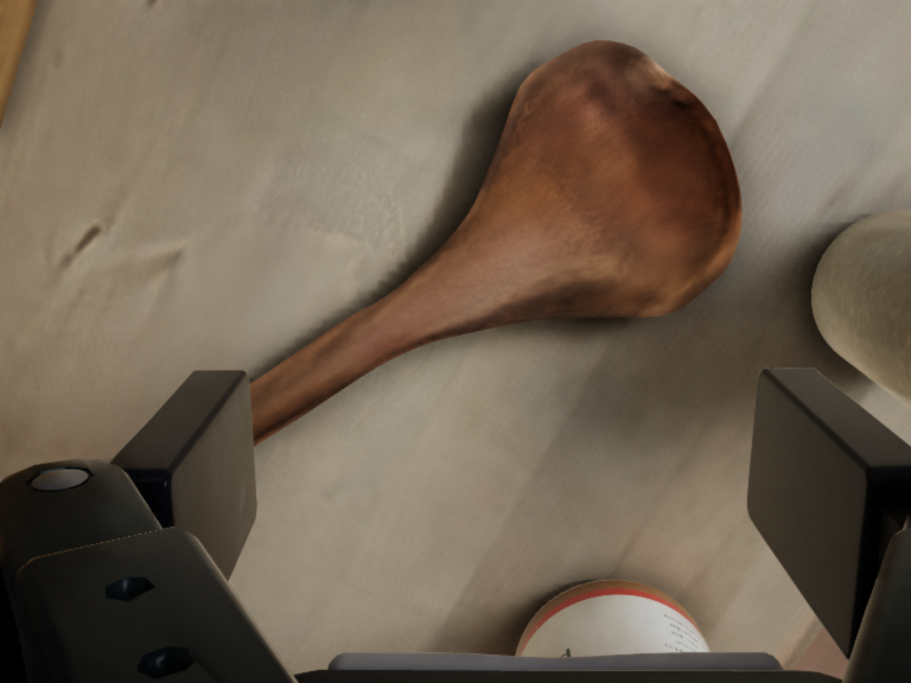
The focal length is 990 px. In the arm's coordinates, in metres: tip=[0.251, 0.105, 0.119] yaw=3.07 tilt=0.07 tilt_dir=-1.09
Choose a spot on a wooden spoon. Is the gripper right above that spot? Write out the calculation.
Wooden spoon: at (571, 164)
Going straight down, the gripper lands at: (496, 294)
Error right in the picture ≈ 0.019 m
Error up in the picture ≈ 0.032 m
Picture right, in the arm's axes = (cos(yaw), sin(yaw)) = (cos(3.07), sin(3.07)) = (-0.997, 0.072)
Picture up, in the arm's axes = (-sin(yaw), cos(yaw)) = (-0.072, -0.997)
Move = error right × picture right + error up × picture up = 0.019 × (-0.997, 0.072) + 0.032 × (-0.072, -0.997) = (-0.021, -0.031) m
Goal = tip + move = (0.251, 0.105) + (-0.021, -0.031) = (0.230, 0.074) m
Length of the move = √((-0.021)² + (-0.031)²) = 0.037 m
Lined up (within 0.02 m)? 0.037 ≥ 0.02, so no
